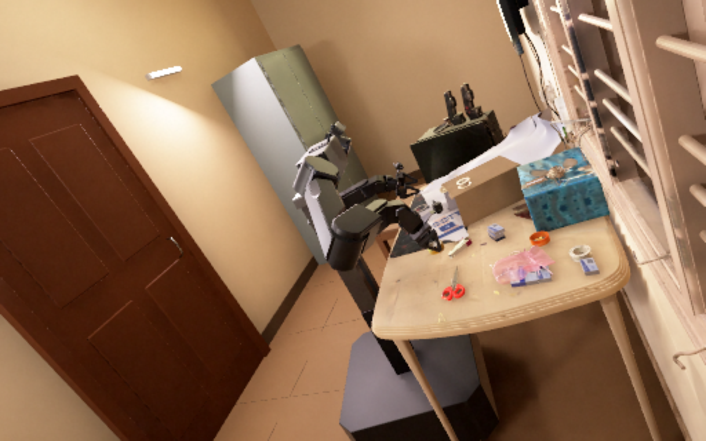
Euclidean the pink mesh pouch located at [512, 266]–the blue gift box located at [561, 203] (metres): 0.26
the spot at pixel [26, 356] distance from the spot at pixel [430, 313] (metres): 1.77
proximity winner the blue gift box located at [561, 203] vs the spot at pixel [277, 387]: blue gift box located at [561, 203]
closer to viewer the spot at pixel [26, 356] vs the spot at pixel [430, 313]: spot at pixel [430, 313]
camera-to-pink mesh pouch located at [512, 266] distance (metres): 1.20
